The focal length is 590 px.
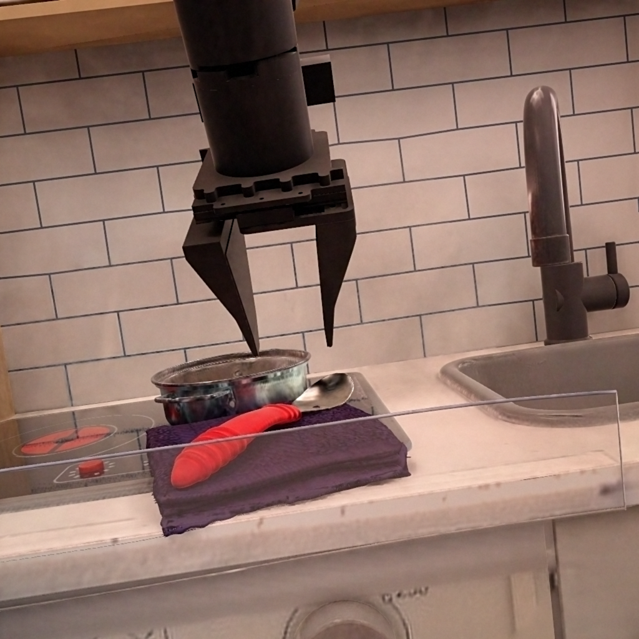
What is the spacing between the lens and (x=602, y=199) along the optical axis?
50.3 cm

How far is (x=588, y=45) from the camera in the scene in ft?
1.609

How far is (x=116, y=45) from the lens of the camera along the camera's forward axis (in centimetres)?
47.0

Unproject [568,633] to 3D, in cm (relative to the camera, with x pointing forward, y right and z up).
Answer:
(24.4, 10.2, -12.9)

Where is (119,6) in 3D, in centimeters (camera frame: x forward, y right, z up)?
(40.9, -13.8, 21.5)

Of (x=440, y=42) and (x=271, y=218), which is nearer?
(x=271, y=218)

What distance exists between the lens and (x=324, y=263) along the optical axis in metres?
0.318

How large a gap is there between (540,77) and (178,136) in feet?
0.990

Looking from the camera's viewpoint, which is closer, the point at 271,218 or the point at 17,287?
the point at 271,218

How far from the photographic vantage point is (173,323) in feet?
1.615

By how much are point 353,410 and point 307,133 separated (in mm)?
150

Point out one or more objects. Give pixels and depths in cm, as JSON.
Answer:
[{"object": "dark tap", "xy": [613, 265], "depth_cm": 47.7}]

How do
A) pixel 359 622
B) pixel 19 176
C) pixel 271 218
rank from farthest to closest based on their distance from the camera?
1. pixel 19 176
2. pixel 271 218
3. pixel 359 622

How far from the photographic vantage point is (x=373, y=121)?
1.596 ft

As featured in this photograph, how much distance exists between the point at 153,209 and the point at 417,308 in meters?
0.233

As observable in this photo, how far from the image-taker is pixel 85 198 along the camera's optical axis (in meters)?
0.479

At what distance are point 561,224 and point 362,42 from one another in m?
0.236

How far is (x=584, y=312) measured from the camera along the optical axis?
0.470m
